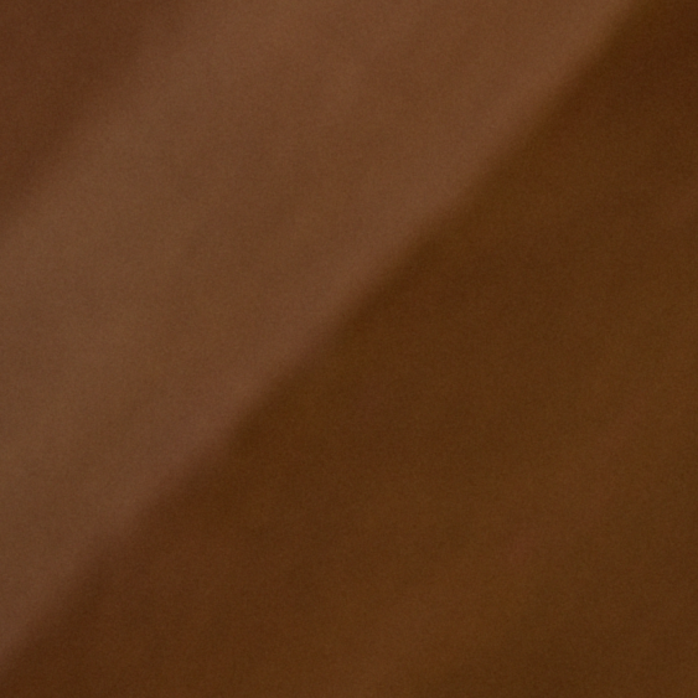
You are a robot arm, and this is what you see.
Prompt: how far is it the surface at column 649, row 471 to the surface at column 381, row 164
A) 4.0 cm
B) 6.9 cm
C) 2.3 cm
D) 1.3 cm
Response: B

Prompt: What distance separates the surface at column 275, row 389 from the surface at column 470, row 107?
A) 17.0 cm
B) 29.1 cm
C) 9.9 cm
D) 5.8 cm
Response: D

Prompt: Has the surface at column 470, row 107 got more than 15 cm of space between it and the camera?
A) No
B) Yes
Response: B

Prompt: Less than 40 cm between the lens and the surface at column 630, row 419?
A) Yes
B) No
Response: A

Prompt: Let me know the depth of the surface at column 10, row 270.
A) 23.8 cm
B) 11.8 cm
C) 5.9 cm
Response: A

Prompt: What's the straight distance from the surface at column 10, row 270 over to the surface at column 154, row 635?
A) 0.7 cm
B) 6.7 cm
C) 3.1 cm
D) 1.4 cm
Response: B

